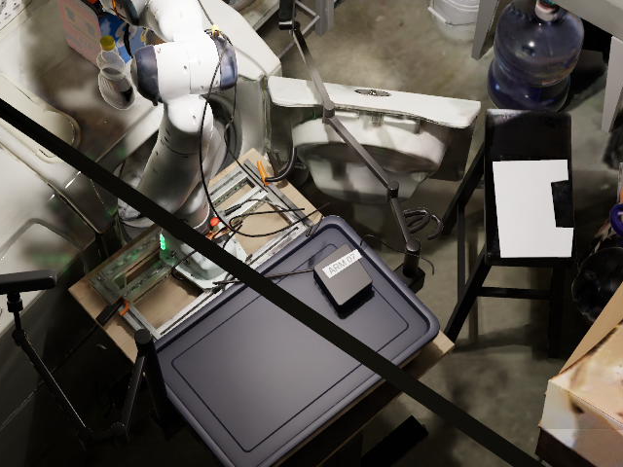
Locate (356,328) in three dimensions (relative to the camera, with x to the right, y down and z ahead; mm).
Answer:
(103, 216, 3122)

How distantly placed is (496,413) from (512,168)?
0.810 metres

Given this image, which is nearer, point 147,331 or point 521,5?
point 147,331

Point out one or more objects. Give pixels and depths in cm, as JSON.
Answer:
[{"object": "small computer", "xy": [338, 271], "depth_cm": 313.0}, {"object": "storage container", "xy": [323, 403], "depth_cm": 304.0}, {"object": "black stool", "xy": [522, 140], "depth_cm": 369.8}, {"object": "white board", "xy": [532, 235], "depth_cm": 355.3}]

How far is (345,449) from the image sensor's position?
3.376 meters

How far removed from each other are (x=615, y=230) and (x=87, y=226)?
1562 millimetres

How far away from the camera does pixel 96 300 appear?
10.873 feet

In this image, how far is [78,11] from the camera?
3336 millimetres

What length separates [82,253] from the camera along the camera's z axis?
341.3cm

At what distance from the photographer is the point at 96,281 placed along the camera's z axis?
10.817ft

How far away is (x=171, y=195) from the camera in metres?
2.960

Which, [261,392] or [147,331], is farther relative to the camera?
[261,392]

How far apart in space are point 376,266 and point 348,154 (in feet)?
1.812

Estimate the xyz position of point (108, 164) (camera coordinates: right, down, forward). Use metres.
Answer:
(-0.507, -0.172, 3.435)

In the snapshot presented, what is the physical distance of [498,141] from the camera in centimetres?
369.9

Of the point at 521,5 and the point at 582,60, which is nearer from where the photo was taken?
the point at 521,5

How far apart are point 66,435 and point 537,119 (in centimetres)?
163.6

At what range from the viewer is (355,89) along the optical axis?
3.571m
